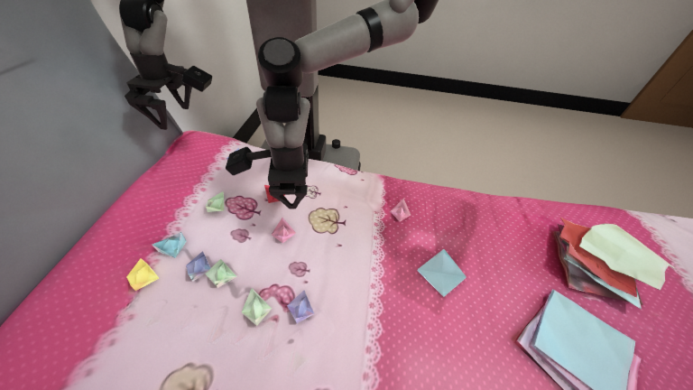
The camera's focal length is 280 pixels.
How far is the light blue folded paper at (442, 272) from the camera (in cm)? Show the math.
Actual span ~ 7.0 cm
Edges: (430, 283), (454, 262)
Apparent span = sqrt((454 - 430)**2 + (283 - 262)**2) = 32 px
Distance from the camera = focal length * actual span / apparent span = 280 * 7.0 / 32 = 61.2 cm
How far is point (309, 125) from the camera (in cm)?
107.9
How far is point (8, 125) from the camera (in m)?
0.457
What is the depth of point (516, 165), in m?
1.639
